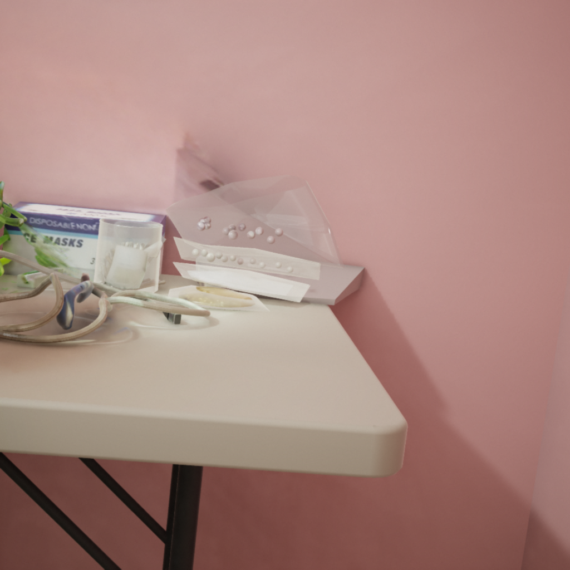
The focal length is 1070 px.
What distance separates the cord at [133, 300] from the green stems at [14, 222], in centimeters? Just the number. 22.2
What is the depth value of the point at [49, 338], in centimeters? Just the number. 101.2
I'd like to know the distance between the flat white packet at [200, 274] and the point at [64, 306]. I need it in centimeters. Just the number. 28.8
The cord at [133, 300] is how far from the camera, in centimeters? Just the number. 110.6
